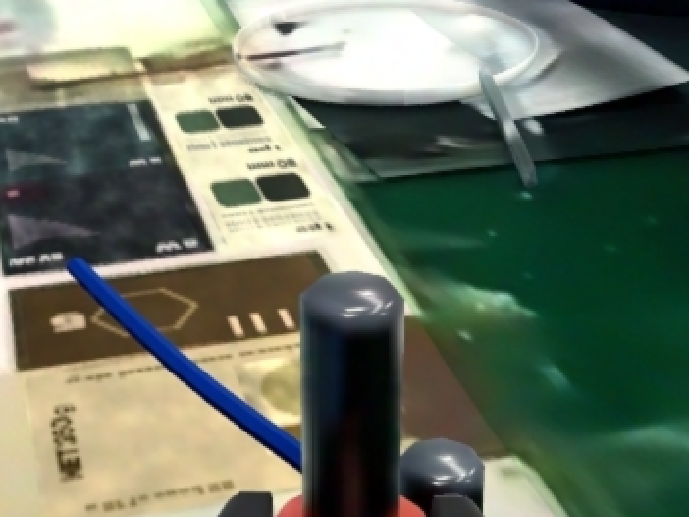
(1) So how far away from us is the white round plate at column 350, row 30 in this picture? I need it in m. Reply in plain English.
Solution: The white round plate at column 350, row 30 lies at roughly 1.106 metres from the camera.
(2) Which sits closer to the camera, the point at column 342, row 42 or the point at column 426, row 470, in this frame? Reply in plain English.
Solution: Looking at the point at column 342, row 42 and the point at column 426, row 470, the camera sits closer to the point at column 426, row 470.
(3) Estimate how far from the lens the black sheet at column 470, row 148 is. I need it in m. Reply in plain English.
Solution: From the viewpoint of this photo, the black sheet at column 470, row 148 is 0.896 metres away.
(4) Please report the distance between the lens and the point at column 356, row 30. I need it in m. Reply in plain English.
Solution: The z-distance from the camera to the point at column 356, row 30 is 1.106 metres.
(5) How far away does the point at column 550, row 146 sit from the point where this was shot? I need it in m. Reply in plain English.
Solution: By my estimate, the point at column 550, row 146 is 0.898 metres from the camera.
